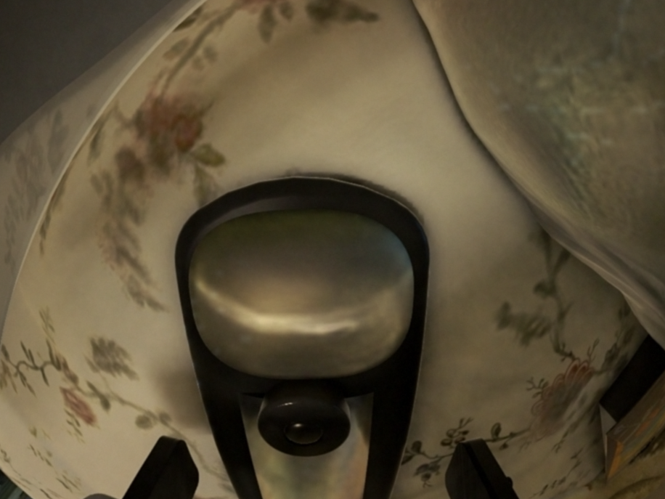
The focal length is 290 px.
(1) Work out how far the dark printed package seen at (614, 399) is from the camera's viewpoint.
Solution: approx. 7.6cm
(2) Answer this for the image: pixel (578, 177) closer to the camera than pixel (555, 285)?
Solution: yes
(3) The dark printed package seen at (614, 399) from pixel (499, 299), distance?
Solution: approx. 9.9cm
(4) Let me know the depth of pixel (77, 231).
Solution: approx. 6.6cm
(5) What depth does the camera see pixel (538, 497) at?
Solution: approx. 9.4cm
